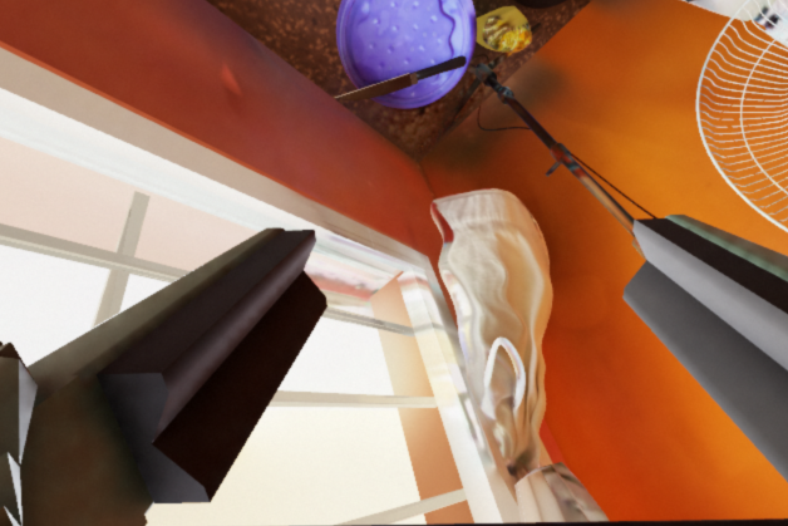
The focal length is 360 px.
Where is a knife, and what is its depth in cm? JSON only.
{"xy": [434, 70], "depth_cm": 61.9}
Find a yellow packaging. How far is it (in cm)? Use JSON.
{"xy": [498, 23], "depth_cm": 72.4}
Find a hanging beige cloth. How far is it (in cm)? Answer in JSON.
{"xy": [478, 268], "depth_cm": 54.9}
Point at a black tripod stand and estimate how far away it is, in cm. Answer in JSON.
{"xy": [591, 185], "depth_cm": 51.9}
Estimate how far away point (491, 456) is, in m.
0.423
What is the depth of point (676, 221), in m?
0.082
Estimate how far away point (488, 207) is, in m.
0.632
